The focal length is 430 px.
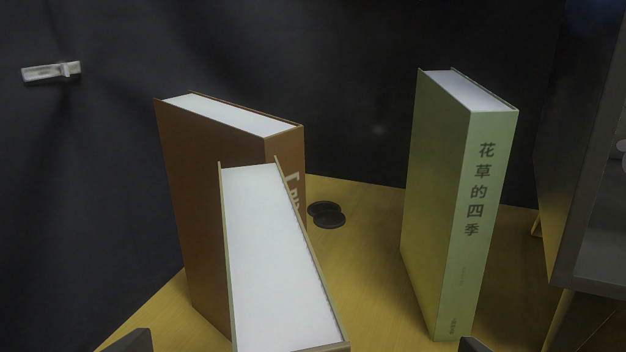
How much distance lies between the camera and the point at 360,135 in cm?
85.2

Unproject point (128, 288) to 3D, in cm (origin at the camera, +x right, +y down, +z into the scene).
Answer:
(-48.2, 29.4, 111.9)

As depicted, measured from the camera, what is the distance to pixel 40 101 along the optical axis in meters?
0.801

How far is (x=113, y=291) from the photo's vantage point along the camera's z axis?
3.548 feet

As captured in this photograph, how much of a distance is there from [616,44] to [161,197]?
3.075 feet

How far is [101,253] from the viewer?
3.380 feet

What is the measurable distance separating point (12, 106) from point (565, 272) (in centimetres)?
86.9

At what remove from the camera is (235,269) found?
0.602ft

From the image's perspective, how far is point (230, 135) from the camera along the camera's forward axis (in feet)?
1.131

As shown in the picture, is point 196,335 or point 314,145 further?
point 314,145

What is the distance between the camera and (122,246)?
1.076 metres

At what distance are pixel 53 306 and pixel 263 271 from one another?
3.182 feet

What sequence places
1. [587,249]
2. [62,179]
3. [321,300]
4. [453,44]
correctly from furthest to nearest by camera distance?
[62,179]
[453,44]
[587,249]
[321,300]

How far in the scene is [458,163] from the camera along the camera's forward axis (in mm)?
389

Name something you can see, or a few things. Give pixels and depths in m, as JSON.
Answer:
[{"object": "green book", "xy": [431, 246], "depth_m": 0.478}, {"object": "dark olive-brown book", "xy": [288, 314], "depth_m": 0.159}]

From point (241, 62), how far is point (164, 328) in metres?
0.522

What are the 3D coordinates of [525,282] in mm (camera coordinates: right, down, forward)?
(282, 141, 570)

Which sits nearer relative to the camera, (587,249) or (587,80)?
(587,80)
